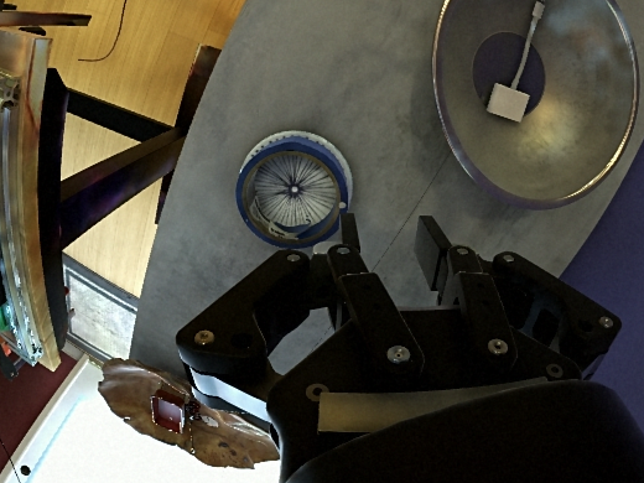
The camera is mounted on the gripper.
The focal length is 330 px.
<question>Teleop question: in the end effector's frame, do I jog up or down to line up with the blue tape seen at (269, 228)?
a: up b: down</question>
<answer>b: down</answer>
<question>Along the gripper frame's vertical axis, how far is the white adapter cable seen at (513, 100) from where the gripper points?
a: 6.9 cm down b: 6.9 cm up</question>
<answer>b: 6.9 cm up</answer>
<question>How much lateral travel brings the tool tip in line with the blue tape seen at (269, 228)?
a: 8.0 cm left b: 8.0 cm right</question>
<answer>a: 8.0 cm left</answer>
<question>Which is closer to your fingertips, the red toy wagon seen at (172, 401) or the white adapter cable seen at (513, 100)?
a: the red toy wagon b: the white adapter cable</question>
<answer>b: the white adapter cable</answer>
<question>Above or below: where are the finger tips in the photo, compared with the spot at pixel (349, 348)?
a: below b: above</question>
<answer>b: above</answer>
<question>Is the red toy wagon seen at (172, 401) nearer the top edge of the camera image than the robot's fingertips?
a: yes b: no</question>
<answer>b: no</answer>
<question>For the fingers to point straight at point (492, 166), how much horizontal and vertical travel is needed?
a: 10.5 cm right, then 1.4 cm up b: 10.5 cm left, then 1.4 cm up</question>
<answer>a: 10.5 cm right, then 1.4 cm up</answer>
